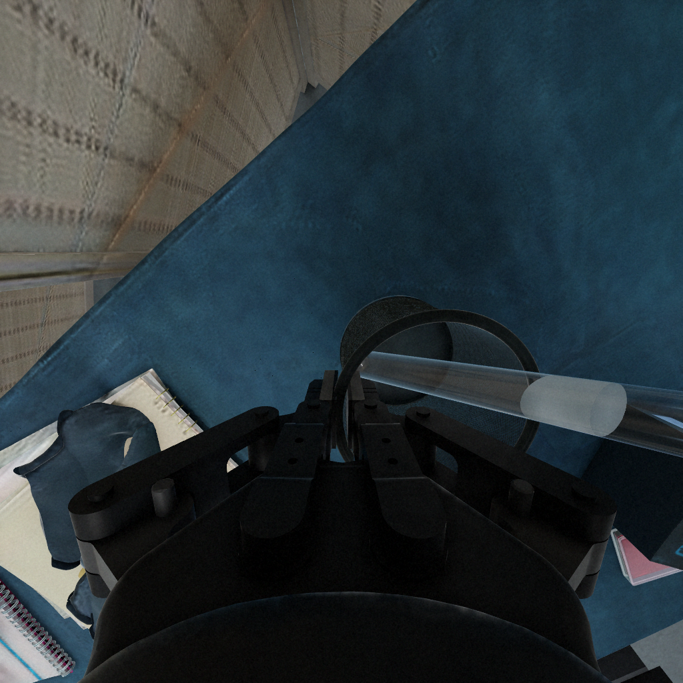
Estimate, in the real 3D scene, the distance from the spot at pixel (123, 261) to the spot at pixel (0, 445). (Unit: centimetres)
approximately 22.8 cm
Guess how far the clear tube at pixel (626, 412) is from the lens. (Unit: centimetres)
approximately 9.3 cm
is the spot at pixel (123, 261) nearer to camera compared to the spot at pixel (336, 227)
no
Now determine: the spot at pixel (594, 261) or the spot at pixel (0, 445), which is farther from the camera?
the spot at pixel (0, 445)
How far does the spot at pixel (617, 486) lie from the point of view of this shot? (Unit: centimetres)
approximately 29.6 cm
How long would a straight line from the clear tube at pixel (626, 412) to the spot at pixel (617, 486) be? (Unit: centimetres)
approximately 29.4 cm
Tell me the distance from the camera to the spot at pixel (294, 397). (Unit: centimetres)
approximately 31.0 cm
